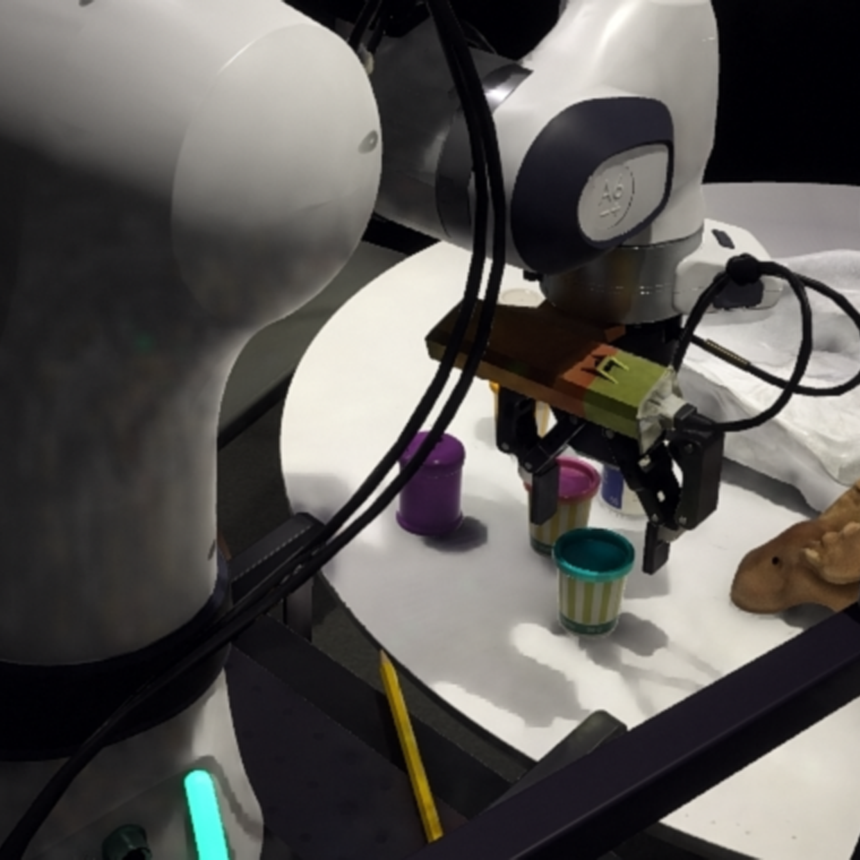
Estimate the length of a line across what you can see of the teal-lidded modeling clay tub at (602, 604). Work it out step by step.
Actual size ≈ 3.8 cm
Edge pixels: (559, 602), (619, 608)
Apparent size = √((619 - 559)² + (608 - 602)²) = 60 px
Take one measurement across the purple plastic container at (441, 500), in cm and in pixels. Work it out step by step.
Actual size ≈ 4.1 cm
Edge pixels: (399, 503), (460, 501)
Apparent size = √((460 - 399)² + (503 - 501)²) = 61 px
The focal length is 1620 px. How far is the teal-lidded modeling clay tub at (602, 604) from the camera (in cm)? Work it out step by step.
Distance from the camera = focal length · actual size / apparent size = 1620 · 3.8 / 60 = 102.6 cm
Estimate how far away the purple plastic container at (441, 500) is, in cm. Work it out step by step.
Distance from the camera = focal length · actual size / apparent size = 1620 · 4.1 / 61 = 108.9 cm
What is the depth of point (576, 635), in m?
1.012
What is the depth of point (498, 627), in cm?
101.8
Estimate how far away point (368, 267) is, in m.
2.226
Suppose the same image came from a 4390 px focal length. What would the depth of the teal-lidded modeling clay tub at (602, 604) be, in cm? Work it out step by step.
Distance from the camera = focal length · actual size / apparent size = 4390 · 3.8 / 60 = 278.0 cm
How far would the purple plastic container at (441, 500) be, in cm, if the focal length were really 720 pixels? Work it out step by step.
Distance from the camera = focal length · actual size / apparent size = 720 · 4.1 / 61 = 48.4 cm
